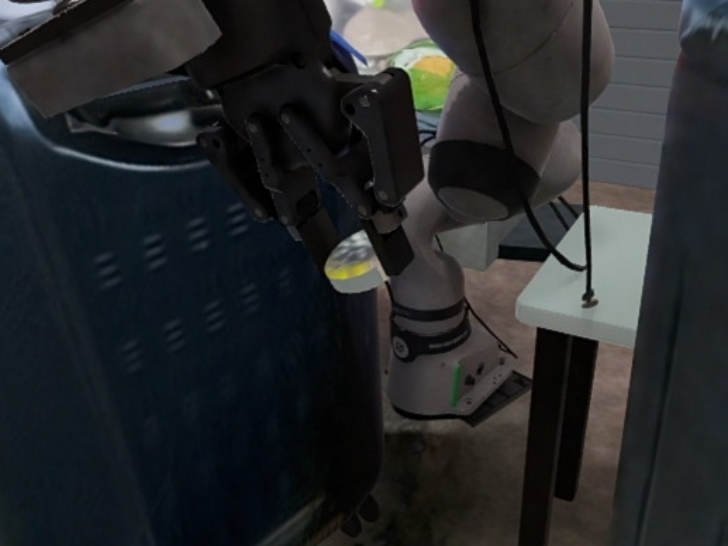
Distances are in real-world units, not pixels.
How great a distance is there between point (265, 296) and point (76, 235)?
0.172 meters

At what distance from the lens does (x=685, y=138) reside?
0.737 feet

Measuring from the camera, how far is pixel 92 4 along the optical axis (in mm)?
260

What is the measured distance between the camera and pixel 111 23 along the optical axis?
0.853 feet

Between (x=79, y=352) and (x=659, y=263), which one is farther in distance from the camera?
(x=79, y=352)

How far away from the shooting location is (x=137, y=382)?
0.543 m

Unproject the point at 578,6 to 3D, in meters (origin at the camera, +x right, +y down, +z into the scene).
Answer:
(0.148, -0.183, 0.485)

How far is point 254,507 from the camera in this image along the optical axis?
678 mm

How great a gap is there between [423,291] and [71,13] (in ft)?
2.476

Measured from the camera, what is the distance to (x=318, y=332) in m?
0.670

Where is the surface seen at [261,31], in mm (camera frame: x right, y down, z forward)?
(-44, -105, 318)

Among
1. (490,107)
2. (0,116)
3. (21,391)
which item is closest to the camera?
(0,116)

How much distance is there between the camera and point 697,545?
0.242 metres

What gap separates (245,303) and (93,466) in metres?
0.172

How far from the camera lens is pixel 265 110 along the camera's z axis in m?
0.363

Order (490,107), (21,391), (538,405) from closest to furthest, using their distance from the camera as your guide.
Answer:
(21,391)
(490,107)
(538,405)

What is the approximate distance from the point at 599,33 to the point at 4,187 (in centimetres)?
41.4

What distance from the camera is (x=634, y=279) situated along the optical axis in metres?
0.618

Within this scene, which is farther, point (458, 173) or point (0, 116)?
point (458, 173)

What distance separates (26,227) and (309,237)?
0.192 m

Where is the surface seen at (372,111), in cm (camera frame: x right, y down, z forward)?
(0.4, -7.2, 31.9)

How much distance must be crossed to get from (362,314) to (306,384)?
0.321ft

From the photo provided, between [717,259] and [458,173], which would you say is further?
[458,173]
